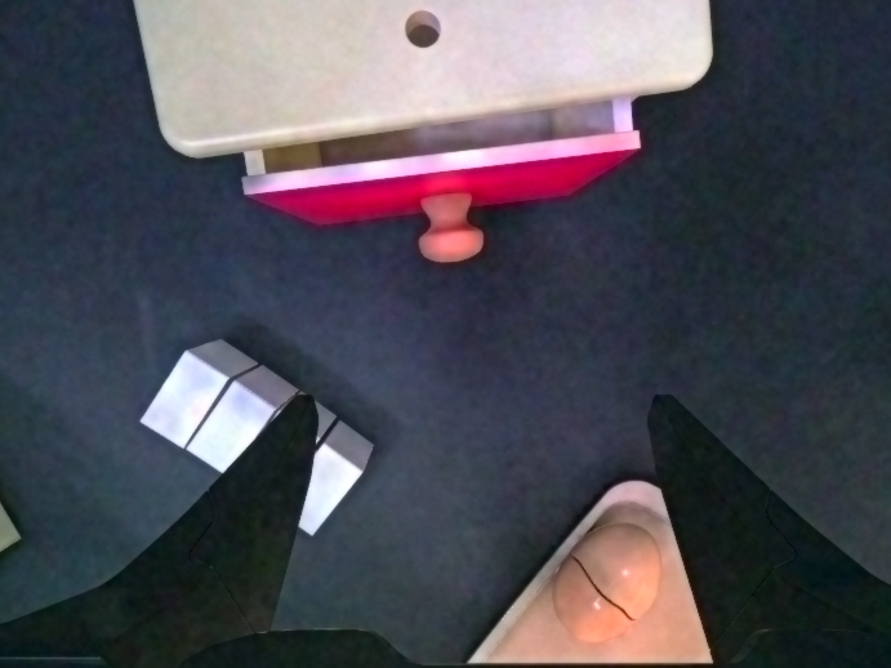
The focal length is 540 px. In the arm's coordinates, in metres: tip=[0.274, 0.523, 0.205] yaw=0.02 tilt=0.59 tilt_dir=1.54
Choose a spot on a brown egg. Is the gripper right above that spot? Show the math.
Brown egg: at (628, 575)
Where the gripper would land: (464, 342)
Gap right in the image ≈ 0.072 m
Gap up in the image ≈ -0.099 m
Image right, in the arm's axes = (cos(yaw), sin(yaw)) = (cos(0.02), sin(0.02)) = (1.000, 0.020)
Image up, in the arm's axes = (-sin(yaw), cos(yaw)) = (-0.020, 1.000)
Move = gap right · image right + gap up · image up = 0.072 · (1.000, 0.020) + (-0.099) · (-0.020, 1.000) = (0.074, -0.098) m
Target = tip + move = (0.274, 0.523) + (0.074, -0.098) = (0.348, 0.425) m
Length of the move = √(0.074² + (-0.098)²) = 0.123 m
Lined up (within 0.02 m)? 0.123 ≥ 0.02, so no
